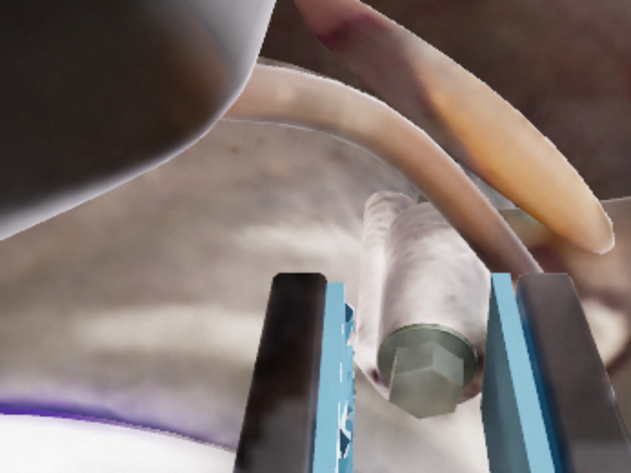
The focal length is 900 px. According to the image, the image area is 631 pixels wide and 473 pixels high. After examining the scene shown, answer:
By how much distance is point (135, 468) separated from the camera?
0.097 metres

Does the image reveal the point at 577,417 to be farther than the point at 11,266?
No

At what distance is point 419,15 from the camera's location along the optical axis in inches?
6.66

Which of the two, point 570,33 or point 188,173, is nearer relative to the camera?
point 188,173

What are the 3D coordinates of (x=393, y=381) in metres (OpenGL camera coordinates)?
(0.009, -0.017, -0.104)

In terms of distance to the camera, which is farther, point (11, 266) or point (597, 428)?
point (11, 266)

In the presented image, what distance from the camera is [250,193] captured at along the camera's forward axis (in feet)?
0.442

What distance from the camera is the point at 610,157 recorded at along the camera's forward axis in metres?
0.182

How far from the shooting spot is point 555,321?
3.61 inches

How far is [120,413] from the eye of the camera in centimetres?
9.9

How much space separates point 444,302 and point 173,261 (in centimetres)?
3.6

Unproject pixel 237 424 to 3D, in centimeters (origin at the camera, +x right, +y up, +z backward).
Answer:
(-0.9, -2.1, -10.2)

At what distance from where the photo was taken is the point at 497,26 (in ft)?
0.553

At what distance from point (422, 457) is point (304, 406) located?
0.115 ft

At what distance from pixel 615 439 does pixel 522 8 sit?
108mm

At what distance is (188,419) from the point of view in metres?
0.100

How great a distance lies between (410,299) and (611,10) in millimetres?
85
